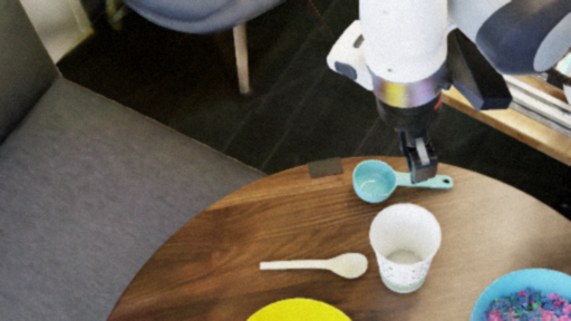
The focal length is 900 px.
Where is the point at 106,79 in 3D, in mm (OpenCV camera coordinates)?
(-543, -245, 2740)

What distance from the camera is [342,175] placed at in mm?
1304

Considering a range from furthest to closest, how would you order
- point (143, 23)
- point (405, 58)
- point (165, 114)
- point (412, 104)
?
1. point (143, 23)
2. point (165, 114)
3. point (412, 104)
4. point (405, 58)

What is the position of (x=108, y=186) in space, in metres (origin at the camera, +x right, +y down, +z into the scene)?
(-0.414, 0.061, 2.115)

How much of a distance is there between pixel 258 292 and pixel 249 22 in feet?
5.621

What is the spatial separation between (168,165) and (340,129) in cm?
62.9

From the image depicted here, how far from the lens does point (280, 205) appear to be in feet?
4.221

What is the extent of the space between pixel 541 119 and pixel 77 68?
1632 mm

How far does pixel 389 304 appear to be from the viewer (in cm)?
119.4

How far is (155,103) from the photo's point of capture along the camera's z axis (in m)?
2.682

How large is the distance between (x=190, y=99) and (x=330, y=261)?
1529 millimetres

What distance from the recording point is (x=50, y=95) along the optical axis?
2281mm

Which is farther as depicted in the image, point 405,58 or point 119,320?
point 119,320

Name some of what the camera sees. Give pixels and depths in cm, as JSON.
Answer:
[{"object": "blue bowl", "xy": [562, 281], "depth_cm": 113.1}, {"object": "teal measuring scoop", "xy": [383, 180], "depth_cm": 128.9}, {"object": "spoon", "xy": [348, 261], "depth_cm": 122.9}, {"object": "cup", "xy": [406, 252], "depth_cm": 122.4}]

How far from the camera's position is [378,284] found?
3.971ft

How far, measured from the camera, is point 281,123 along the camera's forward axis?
261.4 centimetres

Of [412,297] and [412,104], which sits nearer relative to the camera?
[412,104]

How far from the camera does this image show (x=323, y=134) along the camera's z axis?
2584 millimetres
